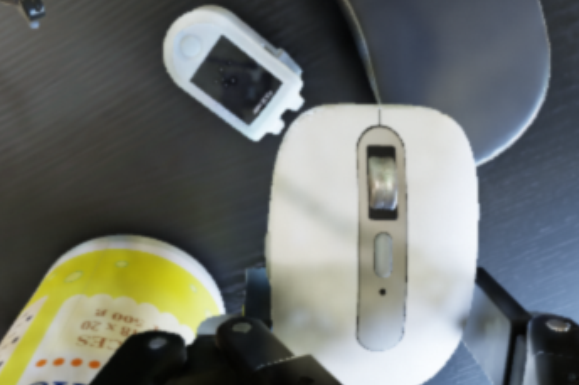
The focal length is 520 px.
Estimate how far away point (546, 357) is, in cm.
10.1
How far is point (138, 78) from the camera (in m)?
0.253
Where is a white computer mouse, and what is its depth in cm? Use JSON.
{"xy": [335, 202], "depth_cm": 13.7}
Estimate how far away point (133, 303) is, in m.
0.234
